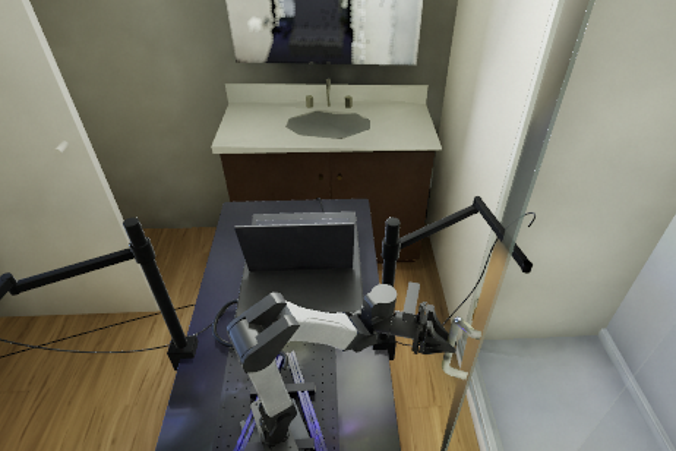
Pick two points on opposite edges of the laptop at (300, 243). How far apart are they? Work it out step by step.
Actual span ~ 32.9 cm
Edge pixels: (240, 246), (353, 242)
Span in the image = sqrt((353 - 240)**2 + (246 - 242)**2) = 113 px
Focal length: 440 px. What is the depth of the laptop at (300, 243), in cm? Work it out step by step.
Depth = focal length * actual span / span in the image = 440 * 32.9 / 113 = 128.1 cm
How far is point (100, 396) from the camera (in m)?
1.966
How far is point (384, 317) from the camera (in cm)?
98.8
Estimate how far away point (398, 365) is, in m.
2.149
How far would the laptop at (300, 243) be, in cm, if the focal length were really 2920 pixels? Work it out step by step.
Depth = focal length * actual span / span in the image = 2920 * 32.9 / 113 = 850.2 cm
